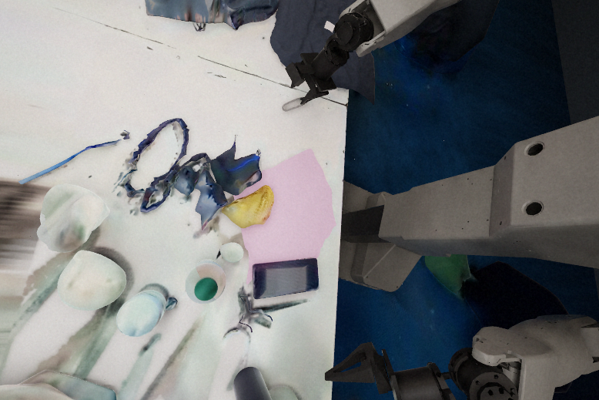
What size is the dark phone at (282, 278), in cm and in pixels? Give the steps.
True size ≈ 17.1 cm
Endpoints: (252, 281), (318, 275)
Size in the image = √((318 - 252)² + (281 - 275)²) = 66 px
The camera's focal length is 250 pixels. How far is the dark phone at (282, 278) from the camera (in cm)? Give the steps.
Depth = focal length × true size / size in the image = 250 × 17.1 / 66 = 64.8 cm
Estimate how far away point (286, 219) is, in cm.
65.4
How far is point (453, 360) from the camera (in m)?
0.388
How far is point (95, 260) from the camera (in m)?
0.448
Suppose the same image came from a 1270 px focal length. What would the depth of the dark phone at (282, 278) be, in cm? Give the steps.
Depth = focal length × true size / size in the image = 1270 × 17.1 / 66 = 329.0 cm
